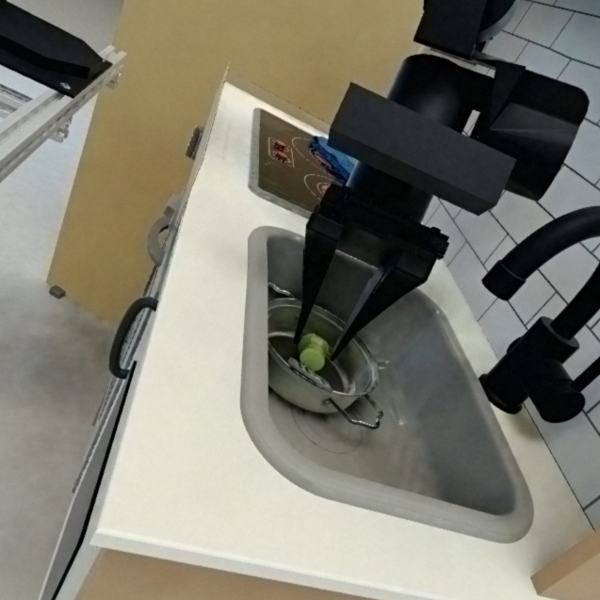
Prompt: which of the tap near column 560, row 403 and the spatula near column 314, row 354 does the camera see from farther away
Tell me briefly.
Response: I'd go with the spatula.

Prompt: Please give distance of the tap near column 560, row 403 from the spatula near column 314, row 354. Tell me briefly.
Response: approx 6 in

Prompt: How far off is the spot at pixel column 427, row 424 from whoever took this picture? Tell me briefly.
Response: 15 in.

Prompt: Along the viewing direction, how far away is the spot at pixel column 495, row 157? Tell me briefly.
Response: Around 10 in.

Prompt: what depth is the spot at pixel column 18, row 328 at
Tell me briefly.
Response: Somewhere near 44 in.

Prompt: Tell me how far into the scene the spot at pixel column 46, row 232 sits, measured from the camera. Tell me briefly.
Response: Its depth is about 56 in.

Prompt: Tell me how far into the scene the spot at pixel column 548, row 109 sits, measured from the camera. Tell me briefly.
Response: It's roughly 12 in from the lens.

Prompt: Range to the spot at pixel column 5, row 364? Tell me briefly.
Response: Around 40 in.

